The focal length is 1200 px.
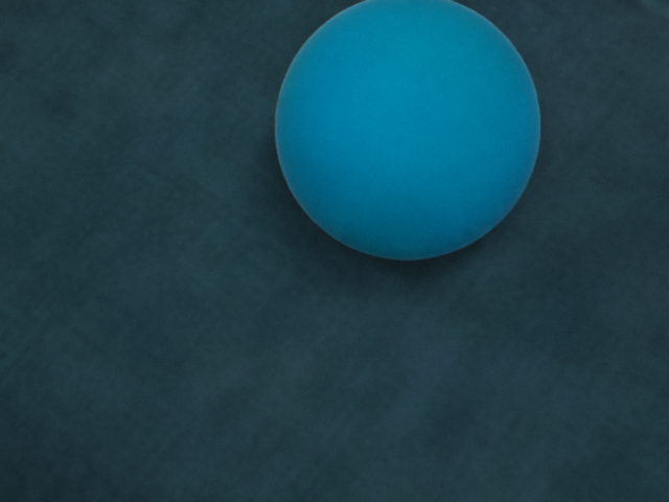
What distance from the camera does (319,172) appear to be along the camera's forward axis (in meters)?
0.275

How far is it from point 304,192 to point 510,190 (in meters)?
0.048

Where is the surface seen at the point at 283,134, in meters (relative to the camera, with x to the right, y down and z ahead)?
(-0.012, -0.028, 0.284)

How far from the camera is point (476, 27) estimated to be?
10.90 inches

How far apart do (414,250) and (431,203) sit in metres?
0.017

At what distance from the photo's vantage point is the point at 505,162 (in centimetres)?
27.4

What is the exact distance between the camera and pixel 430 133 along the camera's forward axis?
26.4 cm

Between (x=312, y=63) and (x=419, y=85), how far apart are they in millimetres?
28

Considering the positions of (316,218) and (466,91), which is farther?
(316,218)

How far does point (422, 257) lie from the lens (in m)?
0.292

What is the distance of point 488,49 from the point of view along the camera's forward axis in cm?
27.4

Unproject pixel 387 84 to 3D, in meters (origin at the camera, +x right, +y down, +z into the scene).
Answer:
(0.012, -0.037, 0.265)

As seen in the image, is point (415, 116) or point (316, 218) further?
point (316, 218)

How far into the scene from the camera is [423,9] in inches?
10.87

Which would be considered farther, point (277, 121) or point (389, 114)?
point (277, 121)

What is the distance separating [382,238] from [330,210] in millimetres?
14

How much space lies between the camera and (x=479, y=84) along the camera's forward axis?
268 millimetres
